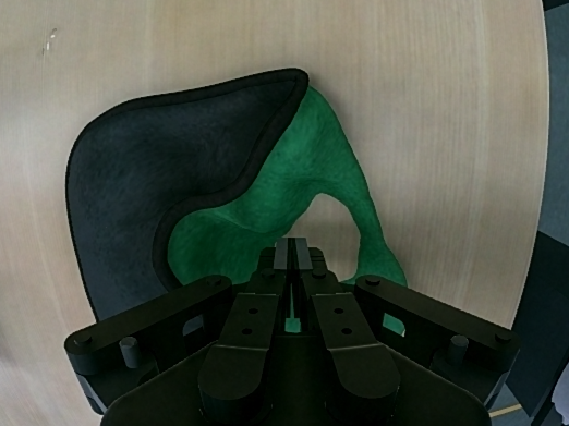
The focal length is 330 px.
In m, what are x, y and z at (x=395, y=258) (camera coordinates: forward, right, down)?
(0.178, 0.063, 0.026)

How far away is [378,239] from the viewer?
17.6 centimetres

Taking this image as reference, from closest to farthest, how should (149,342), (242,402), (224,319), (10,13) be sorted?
(242,402) → (149,342) → (224,319) → (10,13)

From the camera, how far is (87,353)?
6.6 cm

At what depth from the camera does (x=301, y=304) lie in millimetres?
113

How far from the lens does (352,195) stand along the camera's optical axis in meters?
0.164

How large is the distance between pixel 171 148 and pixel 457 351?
14.9 cm

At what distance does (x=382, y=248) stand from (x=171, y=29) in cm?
16.7

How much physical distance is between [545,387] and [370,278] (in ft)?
1.010

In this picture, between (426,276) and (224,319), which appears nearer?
(224,319)

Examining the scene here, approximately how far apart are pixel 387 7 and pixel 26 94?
8.85 inches

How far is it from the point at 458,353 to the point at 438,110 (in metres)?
0.132

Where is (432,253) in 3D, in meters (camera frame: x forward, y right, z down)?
(0.180, 0.087, 0.024)

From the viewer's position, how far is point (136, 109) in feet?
0.480

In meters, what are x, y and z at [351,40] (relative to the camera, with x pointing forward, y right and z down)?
(0.149, 0.034, -0.088)

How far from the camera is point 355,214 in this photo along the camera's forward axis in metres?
0.171

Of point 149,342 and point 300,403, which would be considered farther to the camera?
point 149,342

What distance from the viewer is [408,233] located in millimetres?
176

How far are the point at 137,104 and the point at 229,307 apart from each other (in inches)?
4.29

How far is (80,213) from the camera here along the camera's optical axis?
0.514 feet

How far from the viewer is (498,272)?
183 millimetres

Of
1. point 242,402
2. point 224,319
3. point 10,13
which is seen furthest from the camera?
point 10,13

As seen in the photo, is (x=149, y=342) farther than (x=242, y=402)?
Yes
